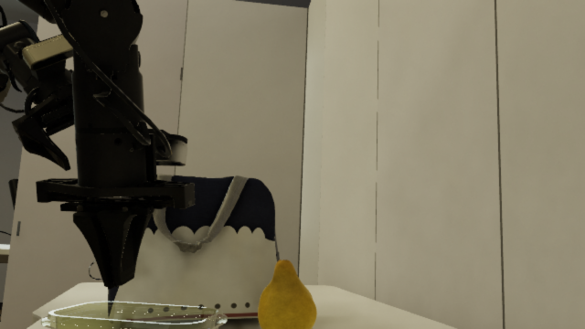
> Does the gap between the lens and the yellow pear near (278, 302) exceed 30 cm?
yep
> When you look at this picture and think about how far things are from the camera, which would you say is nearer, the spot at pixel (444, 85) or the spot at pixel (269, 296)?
Closer: the spot at pixel (269, 296)
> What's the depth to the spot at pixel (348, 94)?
125.7 cm.
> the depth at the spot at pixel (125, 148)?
Roughly 39.1 cm from the viewpoint.
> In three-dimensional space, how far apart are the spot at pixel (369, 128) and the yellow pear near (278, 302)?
62.9 cm
